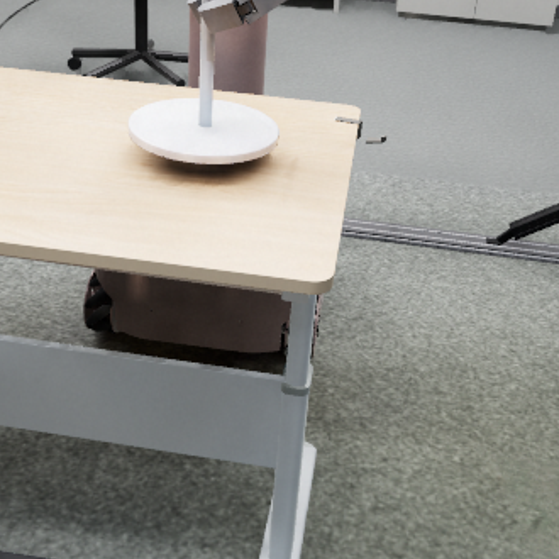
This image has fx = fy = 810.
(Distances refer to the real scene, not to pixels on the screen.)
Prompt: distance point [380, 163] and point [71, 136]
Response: 1.71 m

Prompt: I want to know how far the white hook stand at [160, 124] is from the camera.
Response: 1.11 m

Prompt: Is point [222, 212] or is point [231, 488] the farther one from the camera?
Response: point [231, 488]

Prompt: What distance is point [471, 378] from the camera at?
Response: 1.75 m

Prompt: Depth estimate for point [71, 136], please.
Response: 1.17 m

